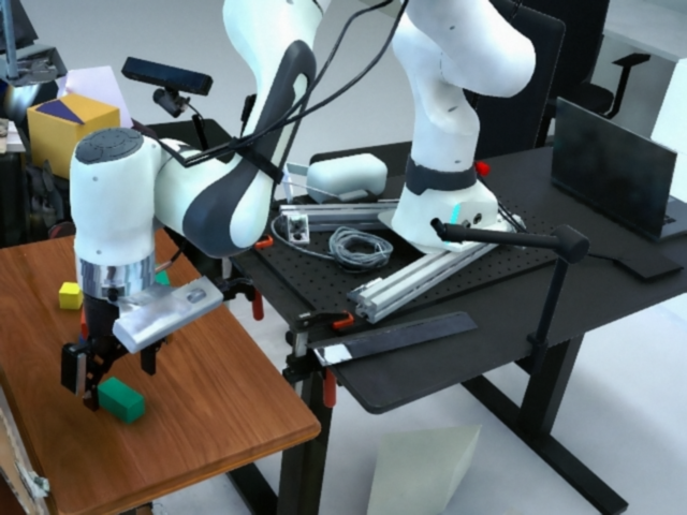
Question: Which one is more distant from the lens: the green rectangular block near (118, 402) or the coiled grey cable near (366, 260)?
Answer: The coiled grey cable

Question: In three-dimensional space, how far apart are the laptop near (612, 180) and the dark grey flat strip near (366, 340)?
Answer: 0.76 m

Question: Say whether the spot at (248, 479) is located less than 1 m from the camera that shot this. (yes/no)
Answer: No

Question: Who is nearer to the camera, the dark grey flat strip near (366, 340) or the laptop near (612, 180)?
Answer: The dark grey flat strip

Question: Is the spot at (454, 45) nearer the camera than the spot at (234, 269) is? (yes/no)
Answer: Yes

